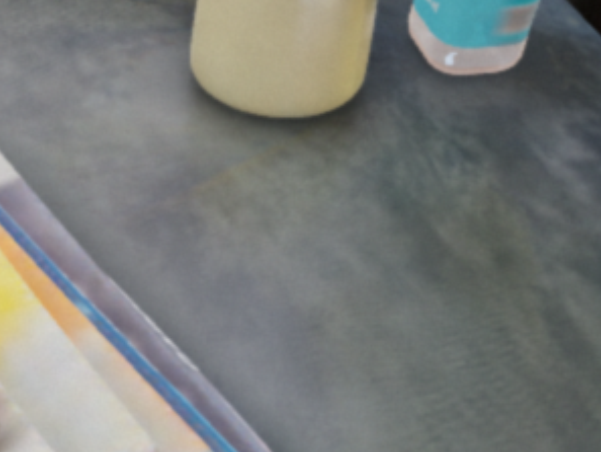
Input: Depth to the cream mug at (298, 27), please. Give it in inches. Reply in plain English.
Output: Looks like 17.5 in.
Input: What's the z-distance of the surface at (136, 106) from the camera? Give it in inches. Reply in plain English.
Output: 18.7 in from the camera.
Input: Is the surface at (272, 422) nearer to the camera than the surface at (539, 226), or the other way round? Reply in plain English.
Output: The surface at (272, 422).
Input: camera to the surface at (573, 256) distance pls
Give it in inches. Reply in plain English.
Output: Close to 17.4 in.
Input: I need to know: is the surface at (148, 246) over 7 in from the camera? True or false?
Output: true
